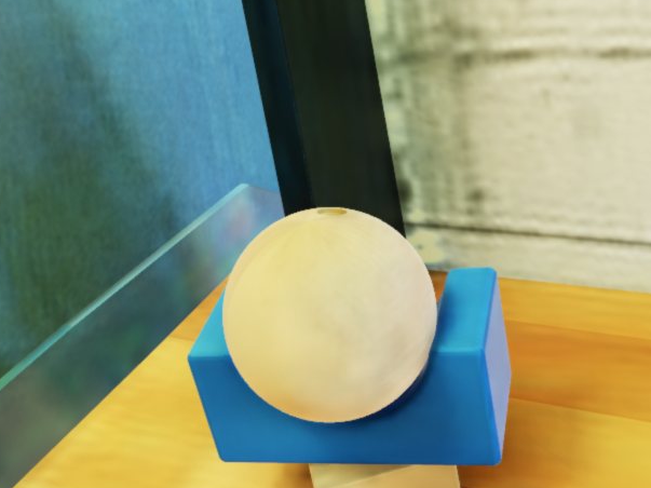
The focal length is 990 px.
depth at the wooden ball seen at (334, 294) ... 17.3 cm.
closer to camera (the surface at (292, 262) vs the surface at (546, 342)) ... The surface at (292, 262).
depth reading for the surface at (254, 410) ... 20.3 cm.
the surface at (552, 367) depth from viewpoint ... 24.3 cm.
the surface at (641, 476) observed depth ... 20.7 cm.
